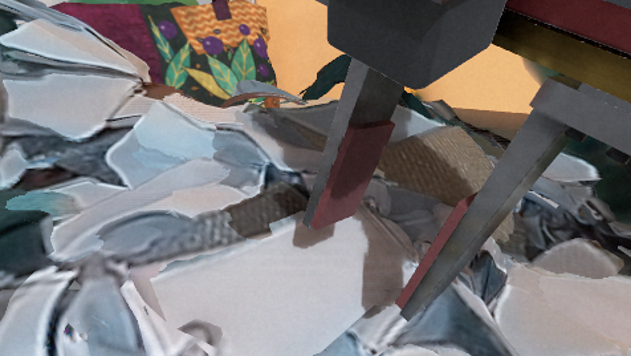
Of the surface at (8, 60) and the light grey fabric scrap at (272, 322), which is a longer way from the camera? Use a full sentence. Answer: Out of the surface at (8, 60) and the light grey fabric scrap at (272, 322), the one further from the camera is the surface at (8, 60).
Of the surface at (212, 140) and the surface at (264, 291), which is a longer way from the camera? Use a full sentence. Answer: Out of the surface at (212, 140) and the surface at (264, 291), the one further from the camera is the surface at (212, 140).
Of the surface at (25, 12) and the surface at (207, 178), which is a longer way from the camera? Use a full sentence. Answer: Out of the surface at (25, 12) and the surface at (207, 178), the one further from the camera is the surface at (25, 12).
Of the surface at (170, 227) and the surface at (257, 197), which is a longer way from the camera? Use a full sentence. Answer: Out of the surface at (170, 227) and the surface at (257, 197), the one further from the camera is the surface at (257, 197).
